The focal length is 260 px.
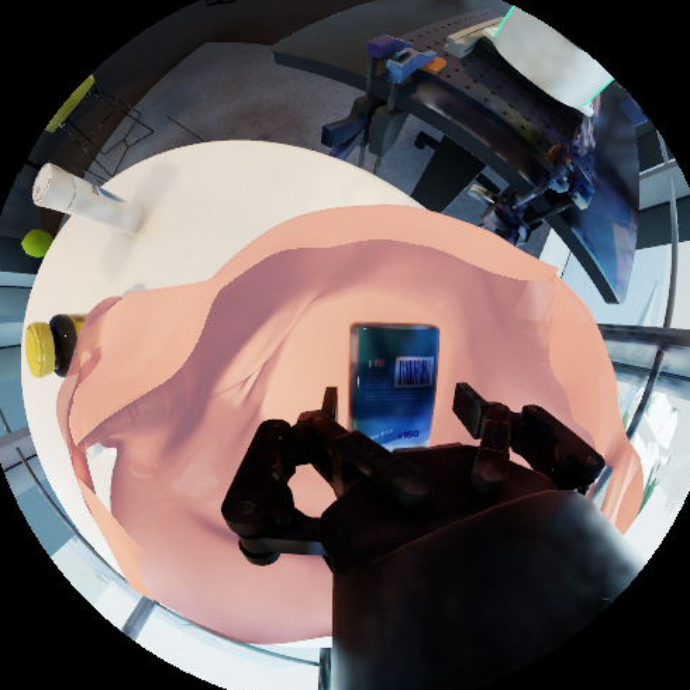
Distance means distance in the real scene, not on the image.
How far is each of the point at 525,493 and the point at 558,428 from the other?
0.048 m

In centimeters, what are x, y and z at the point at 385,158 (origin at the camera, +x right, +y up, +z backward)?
(21.7, 103.0, -114.1)

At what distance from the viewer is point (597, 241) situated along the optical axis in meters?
0.184

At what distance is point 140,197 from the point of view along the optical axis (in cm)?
17.0

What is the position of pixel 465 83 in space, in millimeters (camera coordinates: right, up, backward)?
(133, 291, -154)

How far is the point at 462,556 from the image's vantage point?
0.028 meters

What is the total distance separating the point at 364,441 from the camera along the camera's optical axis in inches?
3.47

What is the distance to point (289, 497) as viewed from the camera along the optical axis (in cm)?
6.6

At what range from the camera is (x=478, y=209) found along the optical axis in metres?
1.167

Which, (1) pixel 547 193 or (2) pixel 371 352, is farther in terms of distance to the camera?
(1) pixel 547 193

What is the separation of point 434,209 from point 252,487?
575mm

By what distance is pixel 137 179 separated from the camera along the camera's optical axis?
167mm

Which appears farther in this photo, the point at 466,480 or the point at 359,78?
the point at 359,78

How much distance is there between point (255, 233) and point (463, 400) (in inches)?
7.51

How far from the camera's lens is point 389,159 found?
1.142 meters

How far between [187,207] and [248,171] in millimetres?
63

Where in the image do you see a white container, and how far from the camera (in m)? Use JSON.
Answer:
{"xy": [95, 203], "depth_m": 0.107}
